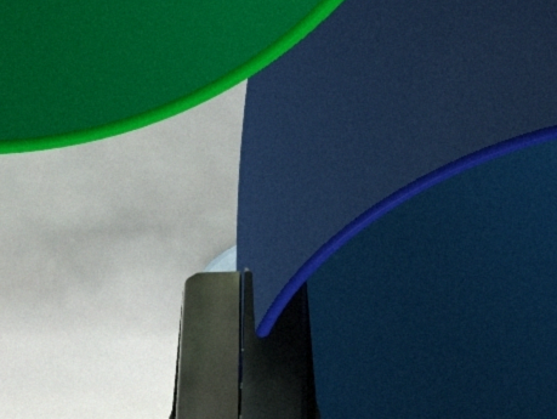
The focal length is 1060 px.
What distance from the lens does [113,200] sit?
0.215 metres

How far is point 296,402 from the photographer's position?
0.111m

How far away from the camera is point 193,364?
0.114 meters

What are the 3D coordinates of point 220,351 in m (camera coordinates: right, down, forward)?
(-0.006, 0.015, 0.116)

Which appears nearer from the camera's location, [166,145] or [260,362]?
[260,362]

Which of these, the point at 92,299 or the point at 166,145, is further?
the point at 92,299

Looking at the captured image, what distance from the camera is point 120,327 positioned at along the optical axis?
0.798 ft

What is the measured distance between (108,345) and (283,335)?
0.138 meters

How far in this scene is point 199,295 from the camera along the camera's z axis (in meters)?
0.121

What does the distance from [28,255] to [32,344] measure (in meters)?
0.030

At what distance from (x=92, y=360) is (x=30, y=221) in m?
0.048

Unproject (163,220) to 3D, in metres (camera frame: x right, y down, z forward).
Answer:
(-0.024, 0.002, 0.221)

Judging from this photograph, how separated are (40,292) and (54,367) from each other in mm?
27

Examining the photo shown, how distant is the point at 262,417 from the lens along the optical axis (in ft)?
0.359

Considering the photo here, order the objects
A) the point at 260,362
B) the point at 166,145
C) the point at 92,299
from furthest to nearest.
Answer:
the point at 92,299
the point at 166,145
the point at 260,362

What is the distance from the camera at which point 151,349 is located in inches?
9.86

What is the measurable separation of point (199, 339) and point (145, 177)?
0.099 metres

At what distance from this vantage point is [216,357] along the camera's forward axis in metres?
0.115

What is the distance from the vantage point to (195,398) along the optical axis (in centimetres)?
11.1

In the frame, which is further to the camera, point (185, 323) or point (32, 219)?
point (32, 219)

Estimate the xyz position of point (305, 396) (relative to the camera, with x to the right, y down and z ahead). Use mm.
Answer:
(3, 20, 113)

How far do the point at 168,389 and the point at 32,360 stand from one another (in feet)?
0.115

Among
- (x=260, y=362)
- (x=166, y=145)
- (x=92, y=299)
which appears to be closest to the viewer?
(x=260, y=362)
